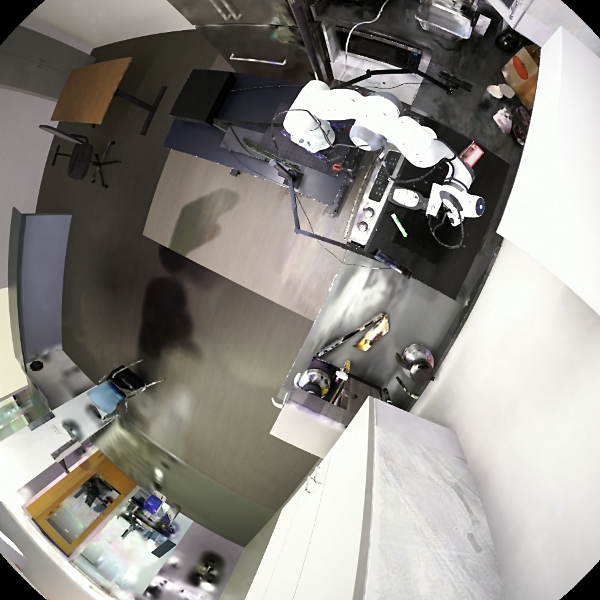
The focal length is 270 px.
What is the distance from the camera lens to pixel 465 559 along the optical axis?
29.9 cm

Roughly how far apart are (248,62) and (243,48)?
0.238 m

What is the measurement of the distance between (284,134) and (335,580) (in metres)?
1.649

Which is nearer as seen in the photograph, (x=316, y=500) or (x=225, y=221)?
(x=316, y=500)

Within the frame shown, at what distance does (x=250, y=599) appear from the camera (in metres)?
0.529

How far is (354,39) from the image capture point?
121.2 cm

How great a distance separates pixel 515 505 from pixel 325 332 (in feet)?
3.757

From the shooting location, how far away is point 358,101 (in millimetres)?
649

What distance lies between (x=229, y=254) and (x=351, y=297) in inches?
58.25

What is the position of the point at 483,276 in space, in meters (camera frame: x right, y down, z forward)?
(0.856, -0.107, 1.069)

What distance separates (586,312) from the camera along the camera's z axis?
415mm

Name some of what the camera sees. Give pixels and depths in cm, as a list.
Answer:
- clear bottle (414, 197): 110.9 cm
- silver pot (416, 362): 116.4 cm
- foil tray (445, 27): 85.1 cm

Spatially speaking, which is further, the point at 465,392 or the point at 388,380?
the point at 388,380

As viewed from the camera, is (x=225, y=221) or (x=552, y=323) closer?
(x=552, y=323)

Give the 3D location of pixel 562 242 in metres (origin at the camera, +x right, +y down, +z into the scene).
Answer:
(0.369, -0.081, 0.251)

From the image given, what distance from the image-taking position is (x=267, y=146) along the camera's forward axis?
1.282m

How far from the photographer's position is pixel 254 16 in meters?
0.990

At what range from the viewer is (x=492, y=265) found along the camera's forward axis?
1.040m
